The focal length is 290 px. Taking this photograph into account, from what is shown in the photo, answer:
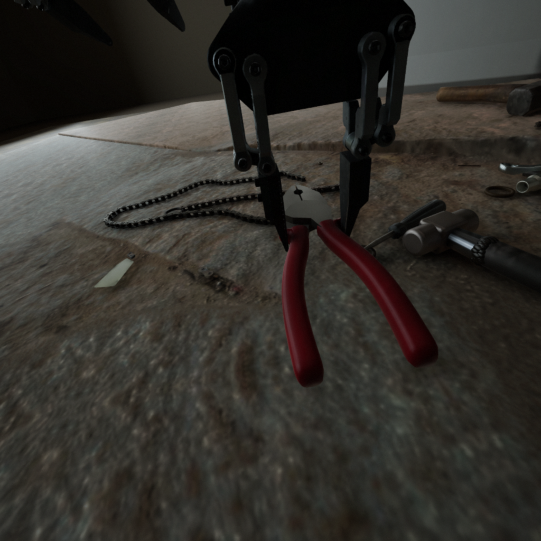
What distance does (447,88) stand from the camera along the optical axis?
2.156ft

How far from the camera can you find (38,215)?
2.054ft

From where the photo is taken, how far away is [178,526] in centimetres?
15.2

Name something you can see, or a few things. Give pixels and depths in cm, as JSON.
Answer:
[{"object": "red handled pliers", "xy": [395, 310], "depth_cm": 13.4}, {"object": "flat off-white strip", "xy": [112, 278], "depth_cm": 34.7}, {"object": "dark metal bicycle chain", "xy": [118, 226], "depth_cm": 46.6}, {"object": "sledge hammer", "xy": [525, 102], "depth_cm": 48.6}]

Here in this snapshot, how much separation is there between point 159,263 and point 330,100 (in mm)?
289

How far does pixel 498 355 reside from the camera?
19.8 cm

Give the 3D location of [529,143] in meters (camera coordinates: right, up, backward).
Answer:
(0.396, 0.194, -0.441)

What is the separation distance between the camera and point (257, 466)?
16.8cm

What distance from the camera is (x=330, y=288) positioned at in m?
0.273

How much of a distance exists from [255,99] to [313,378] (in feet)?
0.414

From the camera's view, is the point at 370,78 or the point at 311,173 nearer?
the point at 370,78

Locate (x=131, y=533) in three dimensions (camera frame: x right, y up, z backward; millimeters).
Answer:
(-74, -140, -153)

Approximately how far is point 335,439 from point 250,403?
6.0cm

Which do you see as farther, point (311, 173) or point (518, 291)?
point (311, 173)

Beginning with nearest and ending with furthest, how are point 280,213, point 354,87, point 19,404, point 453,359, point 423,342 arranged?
1. point 423,342
2. point 354,87
3. point 280,213
4. point 453,359
5. point 19,404

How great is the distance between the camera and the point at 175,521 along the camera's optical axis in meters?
0.154

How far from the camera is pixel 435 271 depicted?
10.81 inches

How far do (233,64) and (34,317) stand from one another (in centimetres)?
33.9
